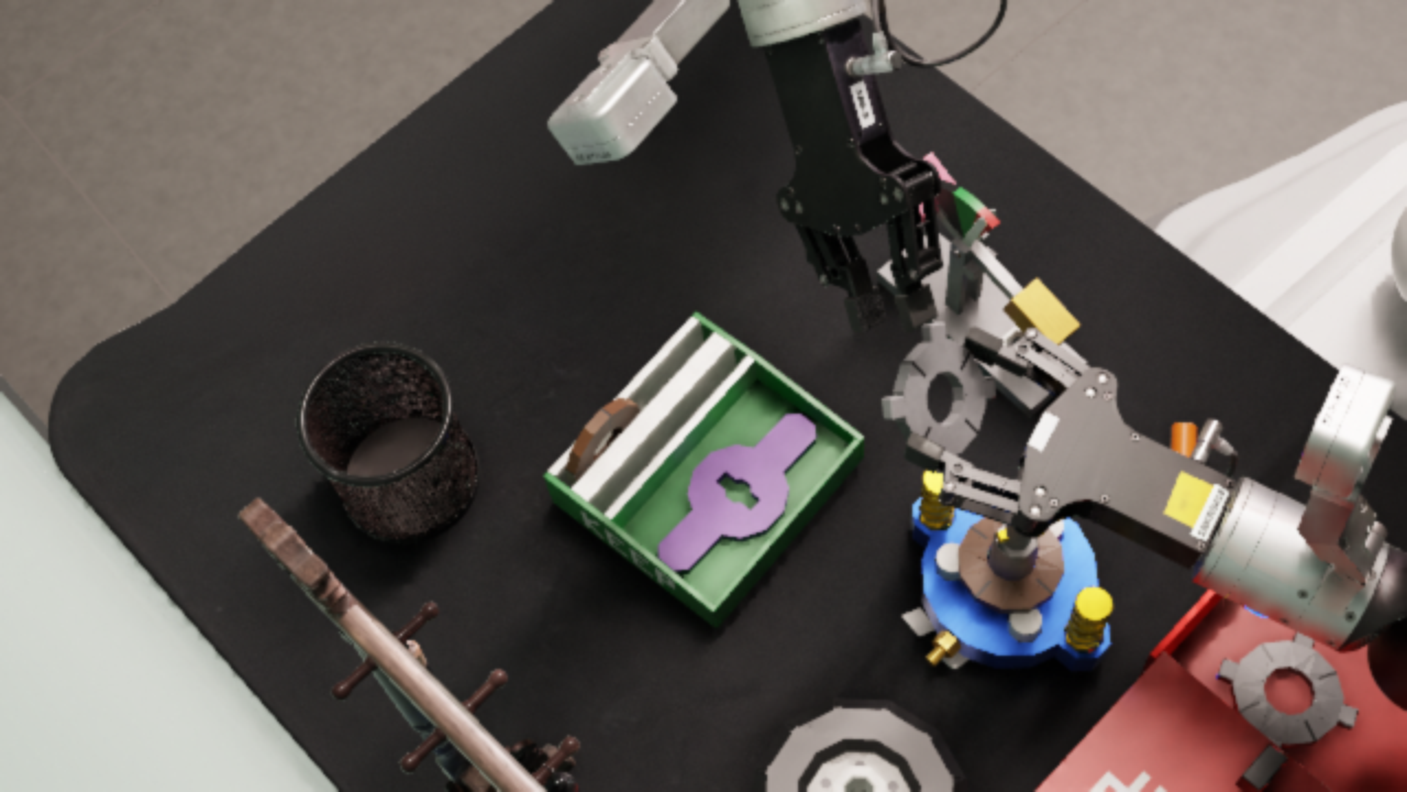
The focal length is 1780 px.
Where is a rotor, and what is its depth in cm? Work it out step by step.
Location: (1326, 709)
Edges: (1259, 647), (1316, 743)
Size in the image = √((1316 - 1259)² + (743 - 647)²) = 112 px
True size ≈ 5.9 cm
Depth = focal length × true size / size in the image = 1780 × 5.9 / 112 = 93.8 cm
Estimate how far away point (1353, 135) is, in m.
1.947
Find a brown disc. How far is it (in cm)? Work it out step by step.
Location: (581, 456)
Edges: (565, 470), (629, 400)
Size in the image = √((629 - 565)² + (470 - 400)²) = 95 px
True size ≈ 5.6 cm
Depth = focal length × true size / size in the image = 1780 × 5.6 / 95 = 104.9 cm
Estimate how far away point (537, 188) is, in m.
1.188
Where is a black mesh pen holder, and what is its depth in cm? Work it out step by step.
Location: (412, 467)
Edges: (344, 352), (436, 536)
Size in the image = √((436 - 344)² + (536 - 352)²) = 206 px
True size ≈ 12.6 cm
Depth = focal length × true size / size in the image = 1780 × 12.6 / 206 = 108.9 cm
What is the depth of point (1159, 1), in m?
2.132
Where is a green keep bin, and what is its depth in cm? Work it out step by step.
Location: (671, 430)
Edges: (625, 558), (783, 374)
Size in the image = √((783 - 625)² + (558 - 374)²) = 243 px
True size ≈ 14.5 cm
Depth = focal length × true size / size in the image = 1780 × 14.5 / 243 = 106.2 cm
